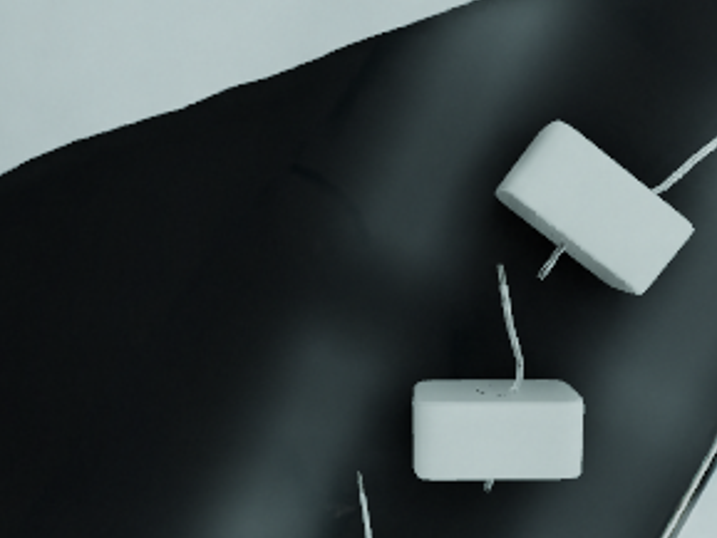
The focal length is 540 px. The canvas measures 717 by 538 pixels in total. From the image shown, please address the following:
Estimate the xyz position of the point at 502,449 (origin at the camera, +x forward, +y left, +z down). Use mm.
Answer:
(113, -33, 41)

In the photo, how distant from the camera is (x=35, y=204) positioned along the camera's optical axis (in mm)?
145

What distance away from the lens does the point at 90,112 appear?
139 mm

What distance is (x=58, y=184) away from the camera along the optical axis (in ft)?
0.473

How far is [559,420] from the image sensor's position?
4.37 inches

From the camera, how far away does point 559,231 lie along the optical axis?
0.110 m

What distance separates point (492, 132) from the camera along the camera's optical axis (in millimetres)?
130

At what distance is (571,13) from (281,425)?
123 millimetres

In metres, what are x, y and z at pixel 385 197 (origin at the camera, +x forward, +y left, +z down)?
(0.134, -0.009, -0.016)

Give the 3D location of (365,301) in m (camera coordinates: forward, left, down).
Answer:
(0.136, -0.004, 0.009)

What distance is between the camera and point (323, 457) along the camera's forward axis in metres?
0.140

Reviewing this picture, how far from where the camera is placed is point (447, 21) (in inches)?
5.11

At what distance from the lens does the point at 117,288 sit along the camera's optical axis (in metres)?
0.144

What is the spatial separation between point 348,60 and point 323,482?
10.6 cm
